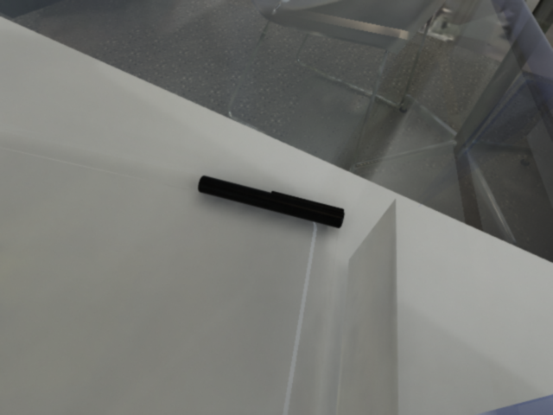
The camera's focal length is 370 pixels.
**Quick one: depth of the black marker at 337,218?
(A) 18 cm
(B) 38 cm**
A

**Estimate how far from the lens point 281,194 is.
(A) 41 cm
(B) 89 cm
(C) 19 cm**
C

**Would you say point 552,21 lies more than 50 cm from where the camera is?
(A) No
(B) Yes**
B

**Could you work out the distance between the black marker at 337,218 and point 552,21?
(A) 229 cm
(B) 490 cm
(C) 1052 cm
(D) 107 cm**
D

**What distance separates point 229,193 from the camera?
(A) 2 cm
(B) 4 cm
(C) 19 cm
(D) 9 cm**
C

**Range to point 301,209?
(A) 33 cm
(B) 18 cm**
B

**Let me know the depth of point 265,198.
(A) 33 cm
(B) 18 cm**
B

